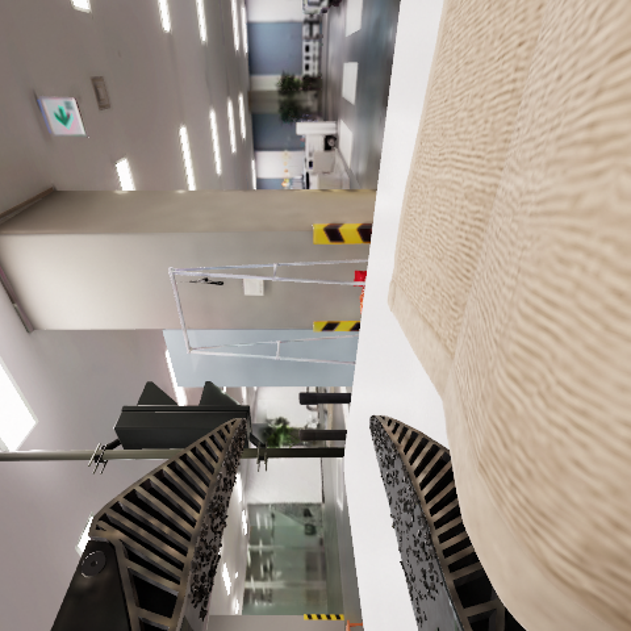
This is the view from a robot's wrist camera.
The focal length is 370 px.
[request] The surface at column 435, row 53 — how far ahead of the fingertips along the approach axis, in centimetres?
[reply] About 9.9 cm, forward only.
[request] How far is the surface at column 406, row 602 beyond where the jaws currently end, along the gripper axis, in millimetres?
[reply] 27 mm forward.
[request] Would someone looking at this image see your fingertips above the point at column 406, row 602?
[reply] Yes.
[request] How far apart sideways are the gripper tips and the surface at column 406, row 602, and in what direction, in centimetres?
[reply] Roughly 9.4 cm to the right for the surface at column 406, row 602.
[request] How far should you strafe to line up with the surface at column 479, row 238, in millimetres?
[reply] It's 47 mm to the right.
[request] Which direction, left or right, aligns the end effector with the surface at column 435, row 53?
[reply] Right, judging by the image.
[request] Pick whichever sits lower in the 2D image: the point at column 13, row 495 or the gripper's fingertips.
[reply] The point at column 13, row 495 is lower in the 2D image.
